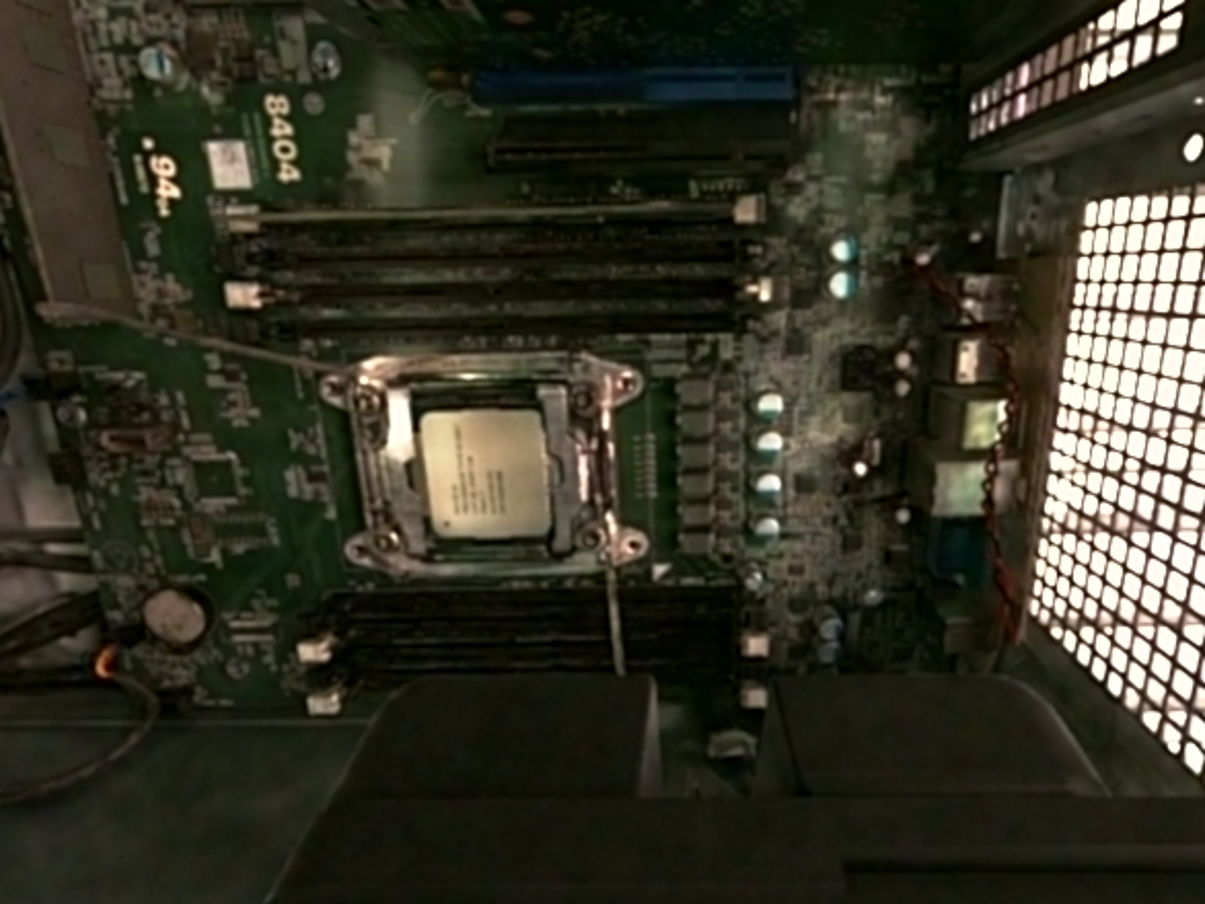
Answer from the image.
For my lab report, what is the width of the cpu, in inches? ~1.9 inches
